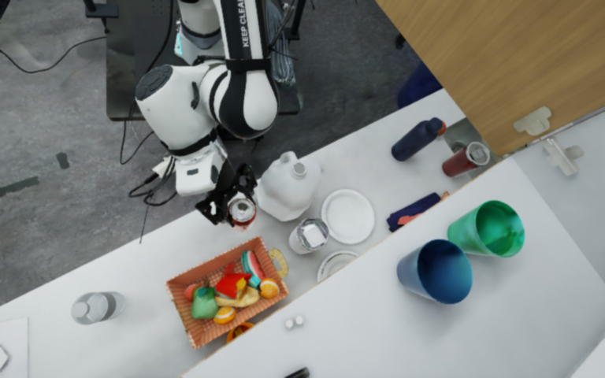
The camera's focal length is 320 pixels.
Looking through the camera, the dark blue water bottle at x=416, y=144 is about 101.1 centimeters away.
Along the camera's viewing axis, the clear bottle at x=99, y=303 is 68.1 centimeters out.
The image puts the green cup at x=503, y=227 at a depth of 47.2 centimeters.
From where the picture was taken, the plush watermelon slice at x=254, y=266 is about 86.4 centimeters away.
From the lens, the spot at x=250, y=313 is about 81.6 centimeters away.
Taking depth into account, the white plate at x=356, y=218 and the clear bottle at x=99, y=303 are 72.5 centimeters apart.
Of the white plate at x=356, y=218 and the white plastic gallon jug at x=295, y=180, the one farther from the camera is the white plate.
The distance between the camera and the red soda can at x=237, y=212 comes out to 69.1 centimeters.
